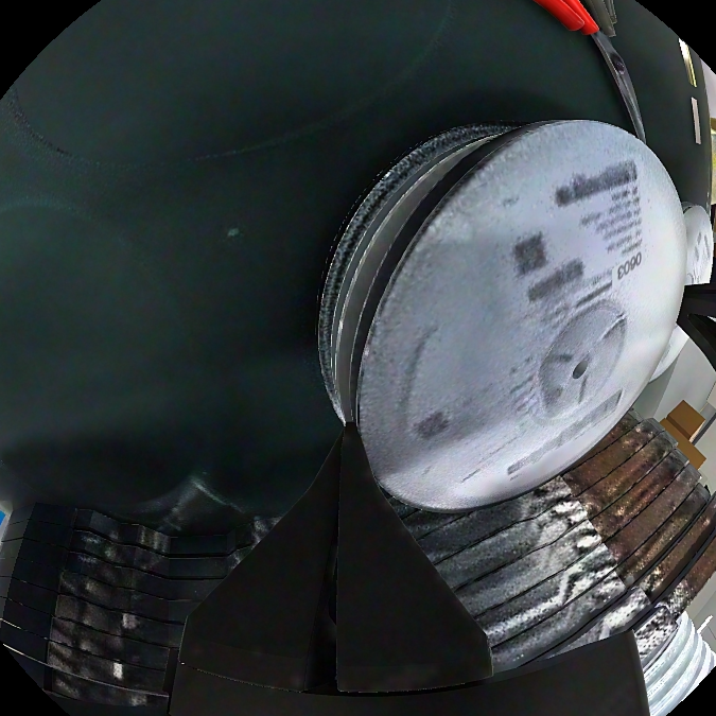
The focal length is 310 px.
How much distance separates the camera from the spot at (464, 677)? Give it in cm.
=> roughly 2.1 cm
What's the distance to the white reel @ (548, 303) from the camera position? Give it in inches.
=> roughly 3.1 in
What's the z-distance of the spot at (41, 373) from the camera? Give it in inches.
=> roughly 4.1 in
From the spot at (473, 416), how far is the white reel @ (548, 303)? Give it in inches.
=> roughly 1.7 in
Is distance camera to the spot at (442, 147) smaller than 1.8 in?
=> no
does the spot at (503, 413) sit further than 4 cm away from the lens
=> yes
